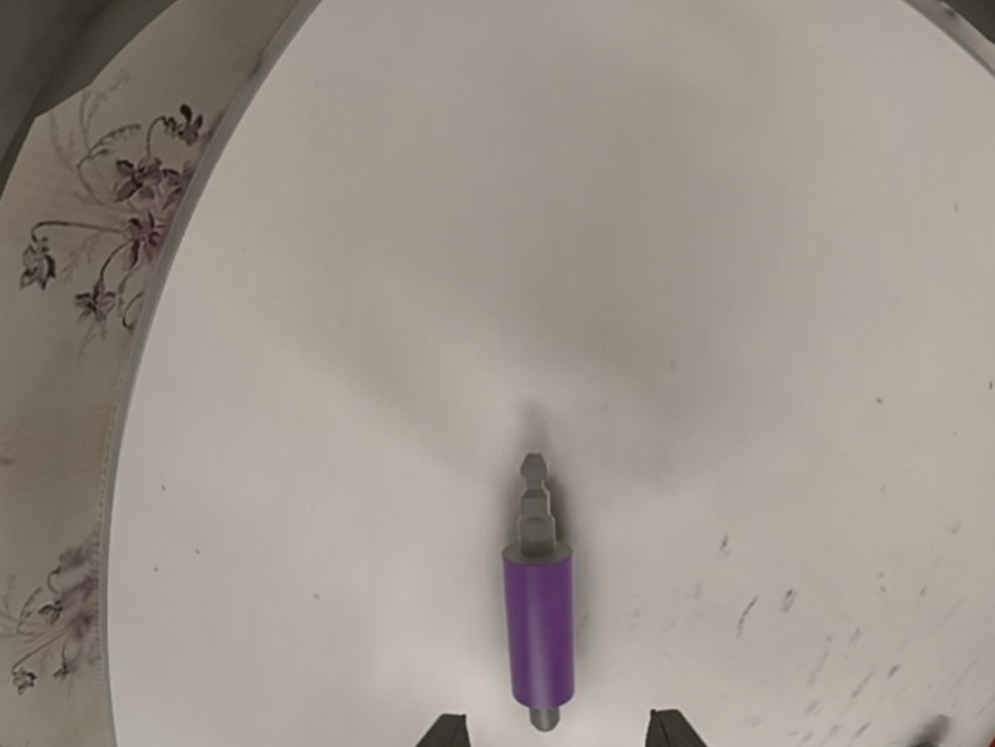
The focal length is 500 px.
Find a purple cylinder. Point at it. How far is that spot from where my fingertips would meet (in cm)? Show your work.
Where the fingertips would meet: at (559, 736), depth ≈ 8.6 cm
Purple cylinder: at (539, 579), depth ≈ 11.3 cm
Ahead = object depth − fingertip depth = 11.3 − 8.6 = 2.7 cm
Right of the fingertips ≈ -0.5 cm
Down from the fingertips ≈ -2.6 cm
Total distance = √(ahead² + right² + down²) = √(2.7² + (-0.5)² + (-2.6)²) = 3.8 cm
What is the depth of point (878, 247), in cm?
12.1
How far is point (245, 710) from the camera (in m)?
0.142
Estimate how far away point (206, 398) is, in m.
0.126
